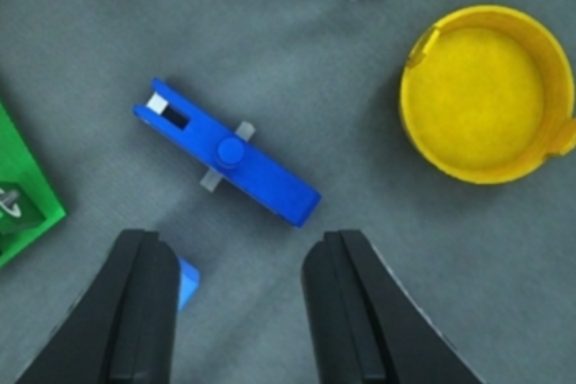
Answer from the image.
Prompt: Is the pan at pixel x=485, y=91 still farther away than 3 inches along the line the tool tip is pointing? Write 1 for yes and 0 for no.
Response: 1

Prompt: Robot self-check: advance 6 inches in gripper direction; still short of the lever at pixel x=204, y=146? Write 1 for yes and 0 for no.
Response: 0

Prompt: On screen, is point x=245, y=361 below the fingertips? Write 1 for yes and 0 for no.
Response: 1

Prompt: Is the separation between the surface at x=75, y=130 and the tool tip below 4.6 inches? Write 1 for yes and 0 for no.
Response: 0

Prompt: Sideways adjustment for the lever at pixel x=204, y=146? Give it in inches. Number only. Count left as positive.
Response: 0.6

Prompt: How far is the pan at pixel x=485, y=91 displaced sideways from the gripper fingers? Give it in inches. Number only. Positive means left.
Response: -5.1

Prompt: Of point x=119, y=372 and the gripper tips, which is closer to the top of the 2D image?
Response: the gripper tips

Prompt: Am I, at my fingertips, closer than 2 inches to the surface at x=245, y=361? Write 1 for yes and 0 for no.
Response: 0

